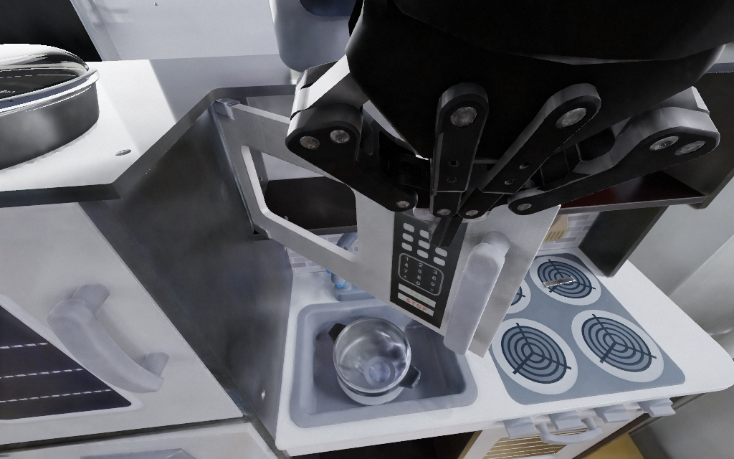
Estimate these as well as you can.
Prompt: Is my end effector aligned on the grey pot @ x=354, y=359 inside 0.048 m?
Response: no

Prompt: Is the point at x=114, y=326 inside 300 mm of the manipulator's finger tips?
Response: yes

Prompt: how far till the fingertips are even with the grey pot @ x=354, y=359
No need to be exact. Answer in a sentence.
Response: The forward offset of the grey pot @ x=354, y=359 from the gripper's fingertips along the gripper's pointing direction is 40 cm.

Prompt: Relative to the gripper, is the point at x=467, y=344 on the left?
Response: no

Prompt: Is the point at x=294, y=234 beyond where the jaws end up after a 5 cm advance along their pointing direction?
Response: yes

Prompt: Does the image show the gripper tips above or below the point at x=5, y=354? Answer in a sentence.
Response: In the image, the gripper tips are above the point at x=5, y=354.

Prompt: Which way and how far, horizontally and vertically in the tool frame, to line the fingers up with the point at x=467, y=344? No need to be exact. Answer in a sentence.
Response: The in-plane displacement from the gripper axis to the point at x=467, y=344 amounts to 2 cm right and 6 cm down.

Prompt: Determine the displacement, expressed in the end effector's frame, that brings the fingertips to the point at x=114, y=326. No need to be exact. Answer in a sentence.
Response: The TCP reaches the point at x=114, y=326 after a tool-frame translation of 21 cm left, 5 cm down and 4 cm forward.

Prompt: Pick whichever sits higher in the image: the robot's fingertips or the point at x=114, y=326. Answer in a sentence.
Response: The robot's fingertips are higher in the image.

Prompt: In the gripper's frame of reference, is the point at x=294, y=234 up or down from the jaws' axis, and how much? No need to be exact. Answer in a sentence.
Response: The up/down move of the end effector in its own frame that lines it up with the point at x=294, y=234 is 5 cm up.

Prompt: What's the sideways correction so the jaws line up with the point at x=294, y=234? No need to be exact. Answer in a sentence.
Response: The horizontal offset in the image from the tool tip to the point at x=294, y=234 is 12 cm left.

